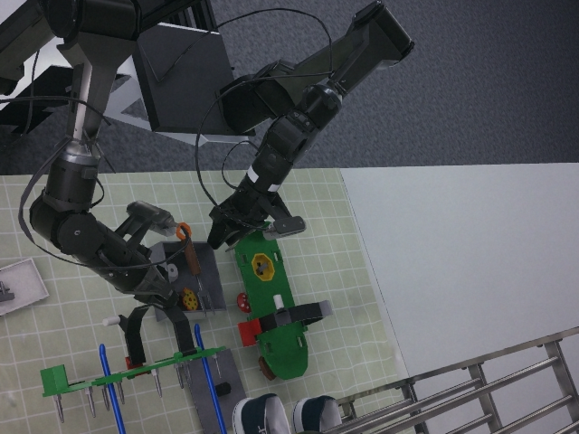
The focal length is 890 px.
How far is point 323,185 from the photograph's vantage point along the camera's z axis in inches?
75.05

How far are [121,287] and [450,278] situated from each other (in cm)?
111.3

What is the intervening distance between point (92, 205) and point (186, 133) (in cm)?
59.0

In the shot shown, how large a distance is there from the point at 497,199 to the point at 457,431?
1.183m

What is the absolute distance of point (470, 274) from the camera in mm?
2188

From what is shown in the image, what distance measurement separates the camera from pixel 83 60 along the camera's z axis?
1.021 m

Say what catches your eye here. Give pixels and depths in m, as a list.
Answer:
- silver metal shoe rack (473, 367): 1.425 m
- dish (23, 291): 1.317 m
- green platform (58, 379): 1.136 m

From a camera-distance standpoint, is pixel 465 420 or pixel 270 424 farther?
pixel 465 420

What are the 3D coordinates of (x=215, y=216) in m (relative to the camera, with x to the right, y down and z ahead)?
(-0.115, -0.001, 1.393)

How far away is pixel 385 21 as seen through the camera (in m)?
1.434

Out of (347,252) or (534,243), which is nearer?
(347,252)

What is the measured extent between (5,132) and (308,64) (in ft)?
3.432

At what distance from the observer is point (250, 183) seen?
139.8 centimetres

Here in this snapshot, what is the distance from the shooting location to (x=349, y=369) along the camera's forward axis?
1.757 m

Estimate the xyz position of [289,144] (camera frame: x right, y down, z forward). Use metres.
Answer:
(0.001, -0.110, 1.350)

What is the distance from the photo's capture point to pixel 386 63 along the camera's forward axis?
143.8 cm

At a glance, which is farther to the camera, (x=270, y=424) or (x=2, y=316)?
(x=270, y=424)

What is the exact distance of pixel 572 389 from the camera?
131.4 cm
